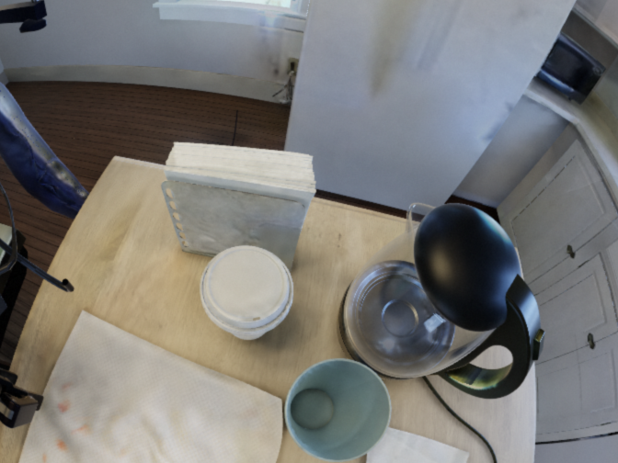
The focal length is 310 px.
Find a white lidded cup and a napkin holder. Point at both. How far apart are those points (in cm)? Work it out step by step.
White lidded cup: pixel (246, 307), depth ≈ 26.4 cm
Napkin holder: pixel (272, 217), depth ≈ 32.0 cm
Offset across the image ≈ 8.2 cm
Depth offset = 32.0 - 26.4 = 5.6 cm
Total distance = sqrt(offset across the image^2 + depth offset^2) = sqrt(8.2^2 + 5.6^2) = 9.9 cm
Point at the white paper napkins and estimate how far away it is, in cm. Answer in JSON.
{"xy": [218, 173], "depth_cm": 27.7}
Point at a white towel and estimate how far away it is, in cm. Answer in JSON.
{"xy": [170, 459], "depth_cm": 25.8}
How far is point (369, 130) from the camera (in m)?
1.232
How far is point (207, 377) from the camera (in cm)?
32.5
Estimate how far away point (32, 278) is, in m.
1.144
